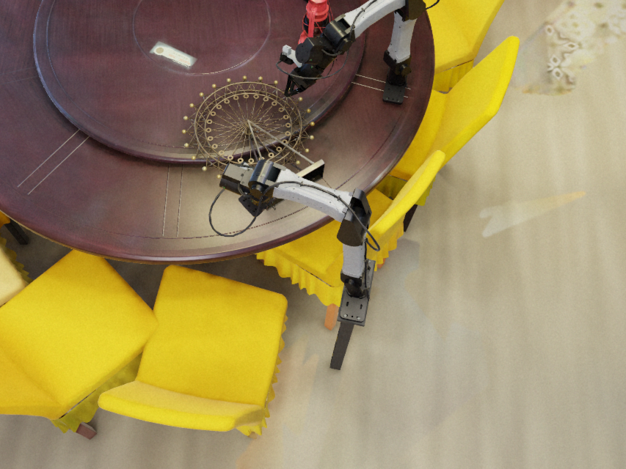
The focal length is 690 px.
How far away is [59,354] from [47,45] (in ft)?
3.459

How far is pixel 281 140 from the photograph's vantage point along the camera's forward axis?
2.159m

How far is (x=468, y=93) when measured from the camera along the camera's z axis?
2525 millimetres

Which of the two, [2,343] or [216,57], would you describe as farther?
[216,57]

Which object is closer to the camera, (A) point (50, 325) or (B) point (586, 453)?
(A) point (50, 325)

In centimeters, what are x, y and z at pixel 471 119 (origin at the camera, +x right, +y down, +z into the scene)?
(52.9, -38.4, 232.2)

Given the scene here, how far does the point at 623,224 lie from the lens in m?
3.082

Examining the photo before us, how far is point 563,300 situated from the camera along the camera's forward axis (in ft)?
9.514

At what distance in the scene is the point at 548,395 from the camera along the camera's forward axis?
2711mm

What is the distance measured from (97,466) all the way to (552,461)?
168.0 cm

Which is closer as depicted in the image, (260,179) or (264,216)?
(260,179)

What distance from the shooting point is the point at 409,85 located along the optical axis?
2408 mm

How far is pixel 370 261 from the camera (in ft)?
6.778

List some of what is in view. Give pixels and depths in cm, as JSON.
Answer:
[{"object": "chair", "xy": [205, 347], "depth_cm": 223.1}]

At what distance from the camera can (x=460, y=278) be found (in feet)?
9.577

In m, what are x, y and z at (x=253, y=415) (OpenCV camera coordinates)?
(-0.175, 0.533, 2.023)

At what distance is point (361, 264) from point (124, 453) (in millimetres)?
1293

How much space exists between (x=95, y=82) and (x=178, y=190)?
1.613ft
